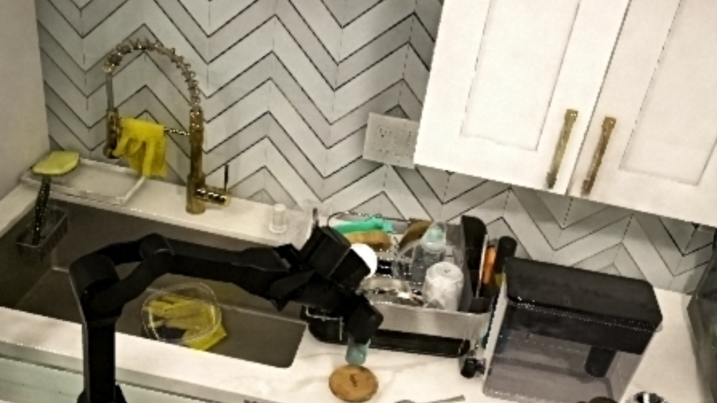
The cabinet door at pixel (668,118) appears at a camera distance of 1.30 meters.
From the viewpoint of this photo, the point at (619,113) is 1.31 meters away.
Depth comparison of the water filter dispenser at pixel (562,370) and the point at (174,175): the farther is the point at (174,175).
The real-world distance between the point at (100,92) and the cabinet door at pixel (668,118) is approximately 1.29 meters.
